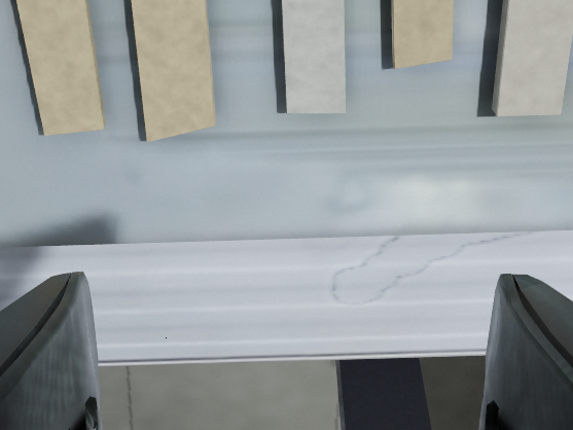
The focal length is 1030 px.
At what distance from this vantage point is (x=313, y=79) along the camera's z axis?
0.186m

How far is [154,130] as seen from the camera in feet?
0.631

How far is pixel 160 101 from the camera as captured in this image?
0.189 metres

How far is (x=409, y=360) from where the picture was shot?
54.4 centimetres

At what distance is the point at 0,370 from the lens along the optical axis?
70 millimetres

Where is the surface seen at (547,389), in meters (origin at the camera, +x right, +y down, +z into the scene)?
(0.019, 0.012, 0.074)

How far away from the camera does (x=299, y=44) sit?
182 millimetres

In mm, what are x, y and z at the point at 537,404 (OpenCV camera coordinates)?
(19, 14, 77)

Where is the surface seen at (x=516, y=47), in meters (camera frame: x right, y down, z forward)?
(0.041, -0.030, 0.182)

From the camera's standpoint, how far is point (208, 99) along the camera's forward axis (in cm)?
18.8

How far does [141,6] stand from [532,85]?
7.1cm

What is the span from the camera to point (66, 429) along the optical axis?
0.265ft

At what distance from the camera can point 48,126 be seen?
191 millimetres

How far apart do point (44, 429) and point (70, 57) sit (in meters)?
0.118
